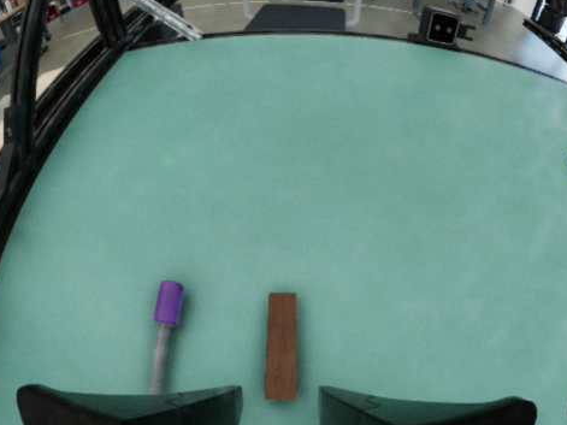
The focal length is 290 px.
To face the rod seen at (167, 293) head-on, the hand should translate 6 cm left and 3 cm up.
Measured sideways from the fingers, the position of the spot at (261, 362) is 1 cm left.
I need to move sideways to line up with the spot at (494, 278), and the move is 13 cm right.
Looking down the gripper's axis, the fingertips are behind the wedge seen at (285, 326) by 3 cm.
The axial distance from the jaws to the rod seen at (167, 293) is 3 cm.
In the gripper's forward direction, the gap from the tips to the spot at (201, 217) measures 7 cm.
Depth aside, aligning with the wedge seen at (285, 326) needs a move of 0 cm right and 2 cm up.
